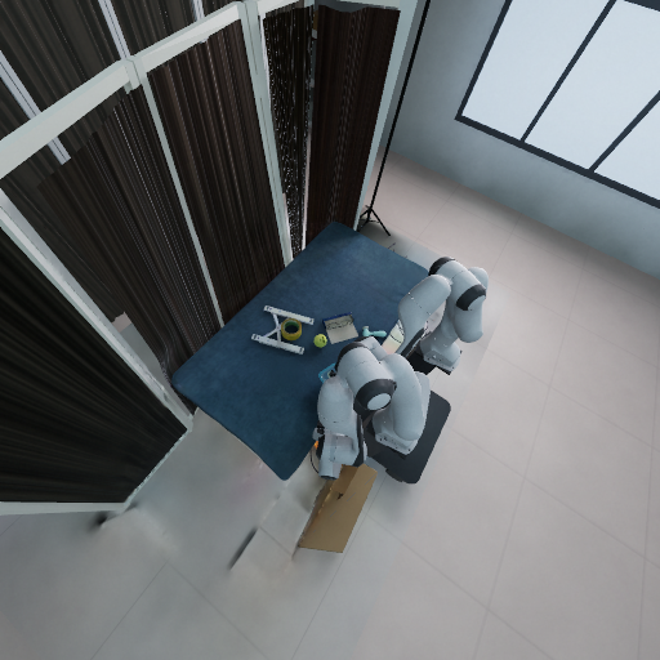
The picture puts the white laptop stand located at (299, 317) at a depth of 1.6 m.
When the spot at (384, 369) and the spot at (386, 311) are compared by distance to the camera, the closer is the spot at (384, 369).
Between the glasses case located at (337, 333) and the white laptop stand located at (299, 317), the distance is 0.2 m.
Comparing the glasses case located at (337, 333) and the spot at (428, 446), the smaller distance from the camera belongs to the glasses case located at (337, 333).
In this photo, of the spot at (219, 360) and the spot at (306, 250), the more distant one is the spot at (306, 250).
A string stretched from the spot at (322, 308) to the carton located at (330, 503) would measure 1.1 m.
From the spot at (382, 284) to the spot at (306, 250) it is 0.5 m.
